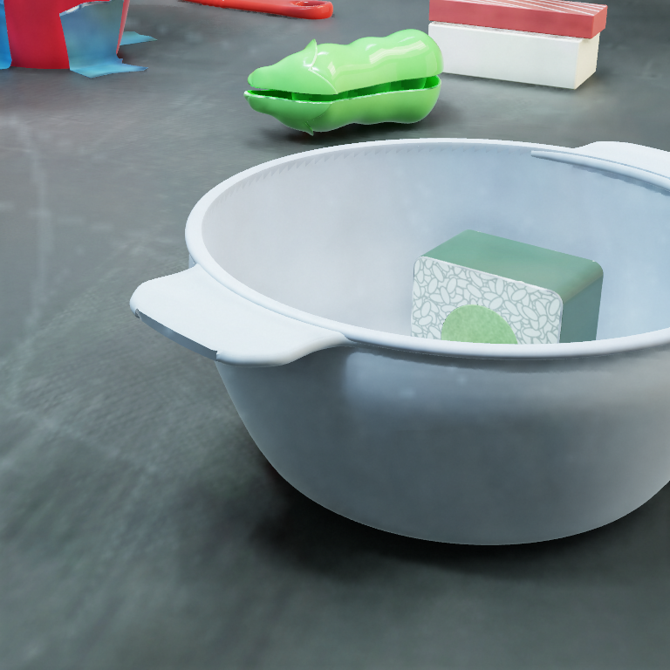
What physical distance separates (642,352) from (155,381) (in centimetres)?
13.5

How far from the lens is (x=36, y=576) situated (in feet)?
0.796

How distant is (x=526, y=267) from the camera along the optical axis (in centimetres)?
28.0

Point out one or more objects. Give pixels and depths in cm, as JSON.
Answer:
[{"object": "green pea pod", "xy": [399, 63], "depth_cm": 49.1}, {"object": "block", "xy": [513, 62], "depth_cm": 57.0}]

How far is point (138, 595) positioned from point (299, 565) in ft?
0.103

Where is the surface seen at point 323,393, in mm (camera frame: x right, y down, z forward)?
(-2, 10, 227)

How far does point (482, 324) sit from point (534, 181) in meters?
0.054

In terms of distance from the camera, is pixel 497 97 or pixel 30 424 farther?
pixel 497 97

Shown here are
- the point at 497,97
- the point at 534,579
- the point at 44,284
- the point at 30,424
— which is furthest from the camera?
the point at 497,97

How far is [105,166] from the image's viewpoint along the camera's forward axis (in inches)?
18.13

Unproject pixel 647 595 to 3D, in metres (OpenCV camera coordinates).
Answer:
(0.059, 0.049, 0.241)

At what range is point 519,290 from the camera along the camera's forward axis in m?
0.274

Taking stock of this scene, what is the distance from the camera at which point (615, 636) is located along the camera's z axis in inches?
9.05

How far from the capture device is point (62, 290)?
0.362 meters

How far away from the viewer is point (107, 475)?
27.5cm

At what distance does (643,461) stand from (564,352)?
37 millimetres

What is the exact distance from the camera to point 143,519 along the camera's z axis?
0.260m

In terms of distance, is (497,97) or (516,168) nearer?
(516,168)
